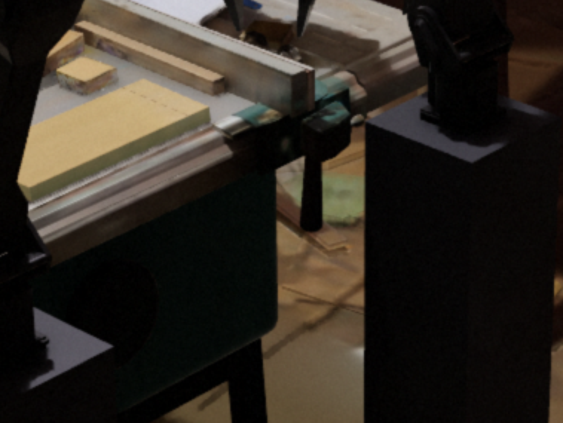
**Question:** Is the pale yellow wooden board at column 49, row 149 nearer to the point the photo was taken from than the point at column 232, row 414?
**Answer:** yep

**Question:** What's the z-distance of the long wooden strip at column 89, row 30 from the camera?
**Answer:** 291 centimeters

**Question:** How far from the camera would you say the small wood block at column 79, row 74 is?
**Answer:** 281 centimeters

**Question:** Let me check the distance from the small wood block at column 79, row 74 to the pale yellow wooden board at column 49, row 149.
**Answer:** 17 centimeters

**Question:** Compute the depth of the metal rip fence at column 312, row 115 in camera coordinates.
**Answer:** 276 centimeters

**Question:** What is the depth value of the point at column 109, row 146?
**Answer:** 266 centimeters

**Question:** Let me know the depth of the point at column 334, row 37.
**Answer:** 293 centimeters

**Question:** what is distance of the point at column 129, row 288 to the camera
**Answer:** 277 centimeters

